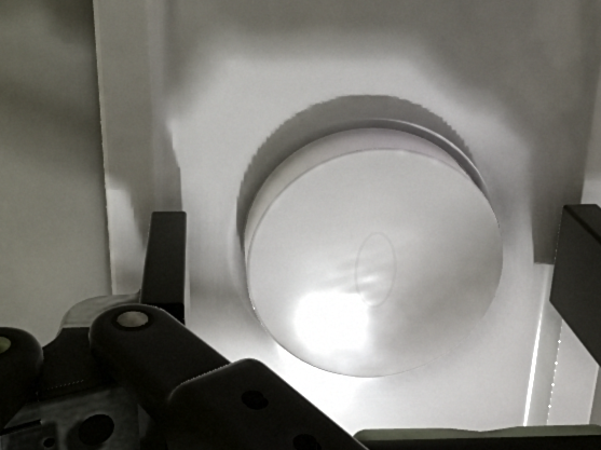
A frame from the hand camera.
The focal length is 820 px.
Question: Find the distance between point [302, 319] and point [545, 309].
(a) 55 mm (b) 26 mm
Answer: a

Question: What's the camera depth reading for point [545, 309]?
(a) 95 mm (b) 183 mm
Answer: b

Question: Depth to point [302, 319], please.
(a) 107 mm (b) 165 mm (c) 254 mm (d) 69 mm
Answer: b

